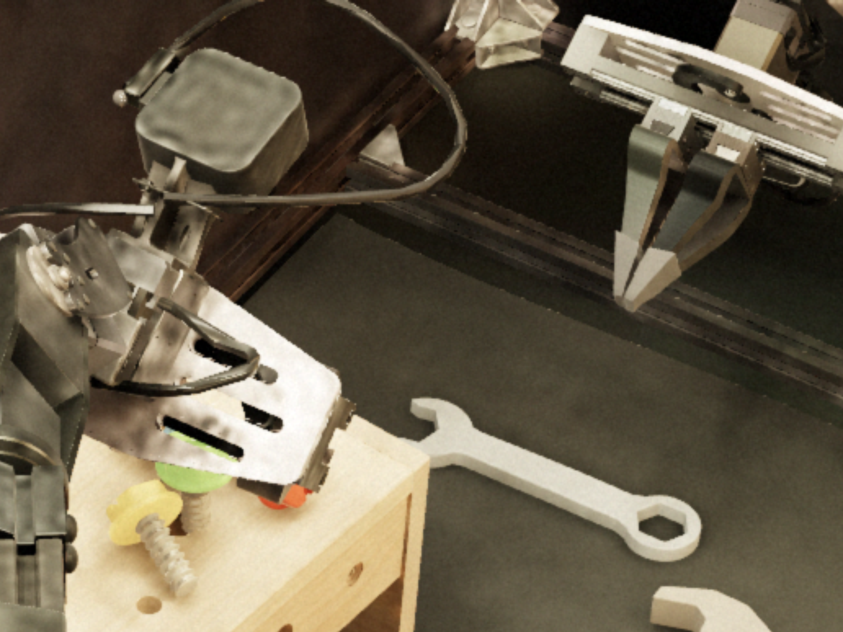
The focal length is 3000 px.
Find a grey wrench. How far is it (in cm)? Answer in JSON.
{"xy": [606, 500], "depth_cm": 146.1}
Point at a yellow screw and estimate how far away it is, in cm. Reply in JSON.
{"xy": [146, 503], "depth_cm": 122.2}
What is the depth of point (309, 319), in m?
1.557
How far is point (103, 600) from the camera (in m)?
1.225
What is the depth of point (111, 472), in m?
1.279
